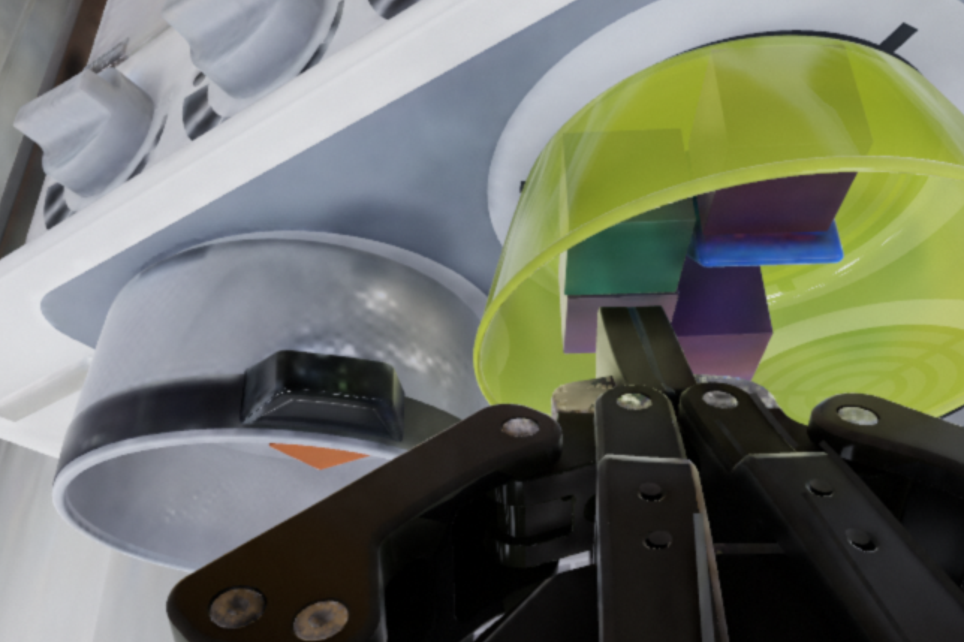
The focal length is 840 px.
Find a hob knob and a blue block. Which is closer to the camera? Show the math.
Hob knob: at (111, 123), depth ≈ 24.8 cm
Blue block: at (833, 247), depth ≈ 16.8 cm
Comparison: 16.8 < 24.8
Closer to the camera: blue block
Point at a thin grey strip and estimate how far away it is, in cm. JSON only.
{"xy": [45, 389], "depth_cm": 28.5}
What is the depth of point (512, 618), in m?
0.09
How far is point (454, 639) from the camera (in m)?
0.11
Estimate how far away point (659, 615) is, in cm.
7.8
